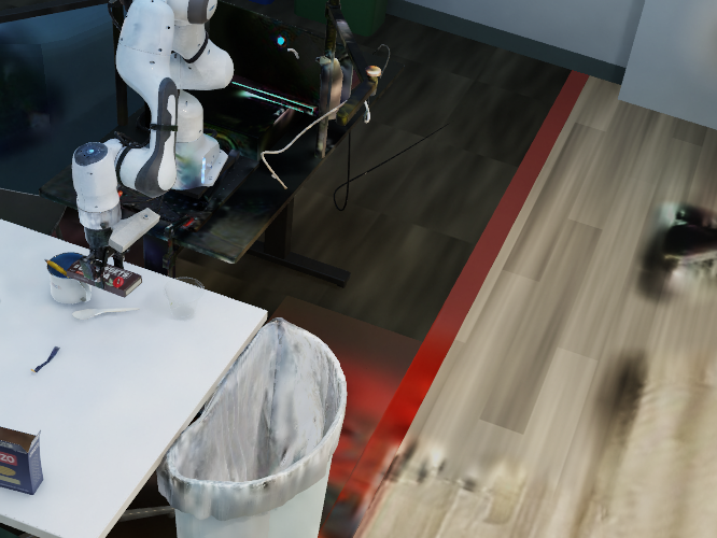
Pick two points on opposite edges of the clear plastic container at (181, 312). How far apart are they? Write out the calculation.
Actual span ≈ 10.1 cm
Edges: (172, 316), (189, 277)
Span in the image = √((189 - 172)² + (316 - 277)²) = 43 px
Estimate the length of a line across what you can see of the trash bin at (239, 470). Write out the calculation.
Actual span ≈ 31.4 cm
Edges: (197, 420), (334, 451)
Span in the image = √((334 - 197)² + (451 - 420)²) = 140 px
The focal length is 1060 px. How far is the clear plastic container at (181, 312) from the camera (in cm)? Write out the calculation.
Distance from the camera = focal length × actual span / span in the image = 1060 × 10.1 / 43 = 249.0 cm
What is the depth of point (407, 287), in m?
3.896
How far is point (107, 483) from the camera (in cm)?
217.8
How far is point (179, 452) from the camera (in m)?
2.327
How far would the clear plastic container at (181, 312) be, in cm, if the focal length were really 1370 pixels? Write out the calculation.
Distance from the camera = focal length × actual span / span in the image = 1370 × 10.1 / 43 = 321.8 cm
